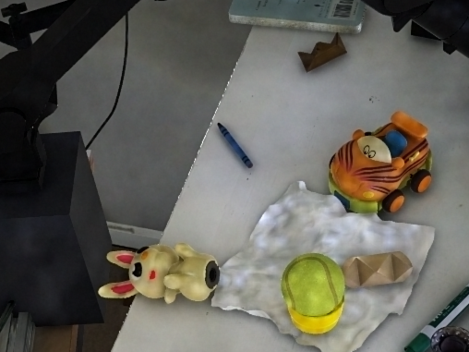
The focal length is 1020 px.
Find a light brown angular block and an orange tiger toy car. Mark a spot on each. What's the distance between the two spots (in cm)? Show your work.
Light brown angular block: pixel (358, 266), depth ~ 106.7 cm
Orange tiger toy car: pixel (378, 181), depth ~ 110.9 cm
Gap in the image plane ~ 9.5 cm
Depth gap = 110.9 - 106.7 = 4.2 cm
Distance = sqrt(gap in the image plane**2 + depth gap**2) = sqrt(9.5**2 + 4.2**2) = 10.4 cm
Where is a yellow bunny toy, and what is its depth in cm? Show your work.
Pixel: (191, 274)
Edges: (156, 244), (159, 297)
Size in the image = sqrt((159 - 156)**2 + (297 - 244)**2) = 53 px
Physical size ~ 5.6 cm
Depth = focal length * physical size / size in the image = 1020 * 5.6 / 53 = 107.8 cm
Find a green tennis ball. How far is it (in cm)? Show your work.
Pixel: (317, 297)
Edges: (280, 284), (344, 284)
Size in the image = 344 - 280 = 64 px
Physical size ~ 6.2 cm
Depth = focal length * physical size / size in the image = 1020 * 6.2 / 64 = 98.8 cm
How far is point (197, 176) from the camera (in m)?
1.210
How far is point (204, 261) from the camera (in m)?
1.057
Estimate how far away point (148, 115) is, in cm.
219.7
